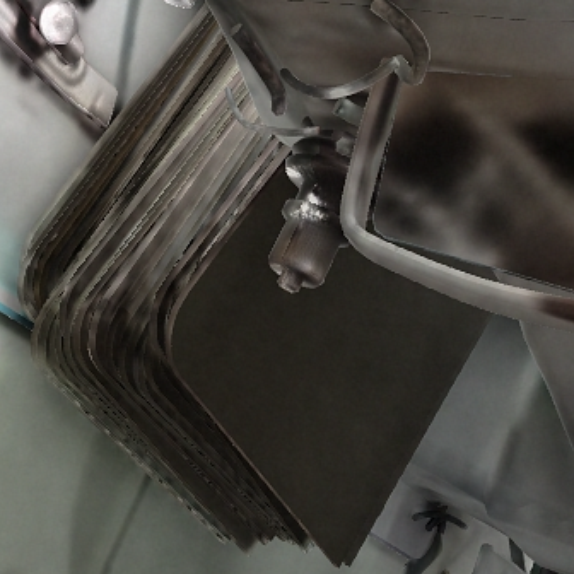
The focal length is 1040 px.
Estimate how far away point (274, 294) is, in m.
0.268
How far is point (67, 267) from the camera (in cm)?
29.9
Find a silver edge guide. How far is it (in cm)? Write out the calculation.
Location: (52, 57)
Opposite edges: (31, 69), (78, 23)
Size in pixels = sqrt((78 - 31)^2 + (69 - 23)^2) = 66 px
True size ≈ 1.8 cm
Depth = focal length * true size / size in pixels = 1040 * 1.8 / 66 = 28.4 cm
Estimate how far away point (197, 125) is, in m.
0.305
